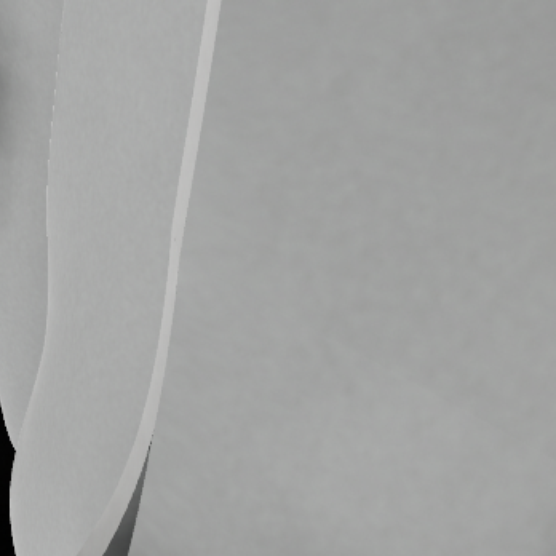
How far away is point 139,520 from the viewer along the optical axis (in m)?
0.12

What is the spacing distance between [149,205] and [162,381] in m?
0.08

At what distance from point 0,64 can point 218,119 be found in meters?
0.16

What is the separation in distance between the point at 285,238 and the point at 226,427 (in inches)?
0.87

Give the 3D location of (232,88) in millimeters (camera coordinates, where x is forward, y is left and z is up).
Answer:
(104, 4, 19)

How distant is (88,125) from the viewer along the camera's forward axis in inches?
8.13

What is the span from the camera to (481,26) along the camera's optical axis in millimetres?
90

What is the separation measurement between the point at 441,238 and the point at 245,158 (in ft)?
0.07

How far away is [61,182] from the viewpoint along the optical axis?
0.22 metres

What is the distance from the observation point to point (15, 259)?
25.4 centimetres

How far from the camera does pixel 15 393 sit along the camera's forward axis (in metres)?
0.27

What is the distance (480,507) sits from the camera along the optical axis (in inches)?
3.53

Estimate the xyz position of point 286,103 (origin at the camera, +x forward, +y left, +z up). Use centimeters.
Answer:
(10.0, -0.1, 1.7)

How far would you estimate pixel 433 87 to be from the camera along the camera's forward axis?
9.2 centimetres

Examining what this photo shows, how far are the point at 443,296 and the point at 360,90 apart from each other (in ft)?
0.07

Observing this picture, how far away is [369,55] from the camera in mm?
95

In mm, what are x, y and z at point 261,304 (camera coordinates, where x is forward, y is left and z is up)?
(105, 2, -3)
